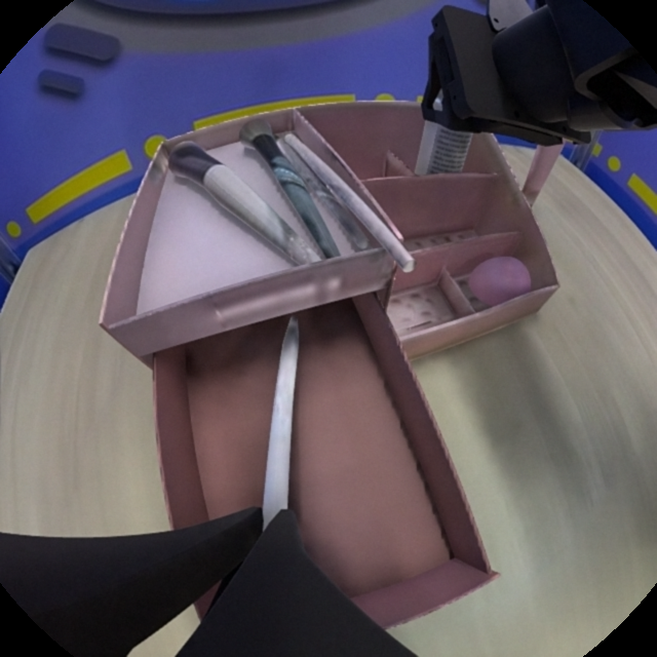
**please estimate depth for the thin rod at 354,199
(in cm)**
9.6

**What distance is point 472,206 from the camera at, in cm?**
22.0

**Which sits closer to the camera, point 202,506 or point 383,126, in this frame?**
point 202,506

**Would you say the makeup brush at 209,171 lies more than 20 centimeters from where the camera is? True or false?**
false

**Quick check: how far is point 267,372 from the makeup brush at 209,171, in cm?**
10.2

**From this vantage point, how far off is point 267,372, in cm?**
12.2

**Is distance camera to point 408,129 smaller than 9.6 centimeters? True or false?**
false

